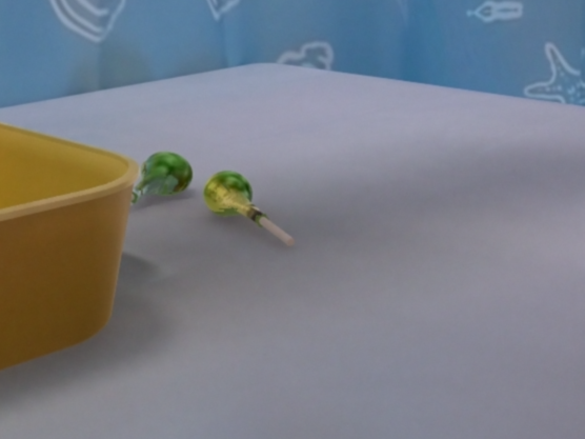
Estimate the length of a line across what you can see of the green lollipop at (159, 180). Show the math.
Real size ≈ 2.6 cm
Edges: (154, 153), (163, 195)
Size in pixels = sqrt((163 - 154)^2 + (195 - 153)^2) = 43 px
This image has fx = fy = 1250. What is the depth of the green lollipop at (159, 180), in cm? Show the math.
Depth = focal length * real size / size in pixels = 1250 * 2.6 / 43 = 75.6 cm
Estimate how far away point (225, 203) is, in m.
0.677
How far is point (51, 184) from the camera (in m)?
0.569
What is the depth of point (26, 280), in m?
0.469
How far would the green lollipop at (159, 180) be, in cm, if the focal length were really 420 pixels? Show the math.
Depth = focal length * real size / size in pixels = 420 * 2.6 / 43 = 25.4 cm
